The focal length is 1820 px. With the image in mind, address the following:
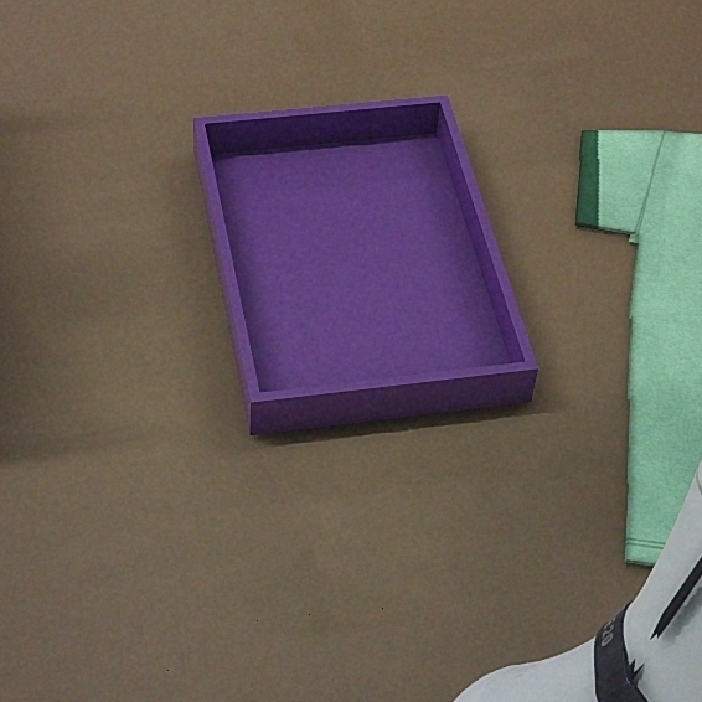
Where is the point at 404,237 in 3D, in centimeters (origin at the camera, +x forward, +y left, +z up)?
(146.0, -4.3, 9.1)

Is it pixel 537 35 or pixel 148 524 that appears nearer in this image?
pixel 148 524

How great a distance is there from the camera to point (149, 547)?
4.139 ft

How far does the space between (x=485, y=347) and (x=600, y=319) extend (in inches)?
3.93

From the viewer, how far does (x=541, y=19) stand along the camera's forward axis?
1651 millimetres

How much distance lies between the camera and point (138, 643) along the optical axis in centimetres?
121.2

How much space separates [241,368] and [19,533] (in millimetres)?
201

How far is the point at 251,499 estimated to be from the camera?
50.89 inches

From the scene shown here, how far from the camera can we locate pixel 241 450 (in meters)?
1.320

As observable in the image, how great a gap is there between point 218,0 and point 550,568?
0.652 meters

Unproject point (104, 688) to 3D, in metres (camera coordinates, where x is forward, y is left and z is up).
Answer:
(1.189, 0.161, -0.221)

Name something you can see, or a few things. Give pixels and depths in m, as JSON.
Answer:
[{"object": "box", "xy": [417, 277], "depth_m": 1.433}]

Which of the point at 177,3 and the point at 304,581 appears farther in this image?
the point at 177,3

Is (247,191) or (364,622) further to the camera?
(247,191)

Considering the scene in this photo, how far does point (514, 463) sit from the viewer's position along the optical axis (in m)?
1.326

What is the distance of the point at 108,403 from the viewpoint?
134.1 centimetres

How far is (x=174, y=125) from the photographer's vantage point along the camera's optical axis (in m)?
1.535

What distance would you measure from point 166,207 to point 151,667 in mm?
424
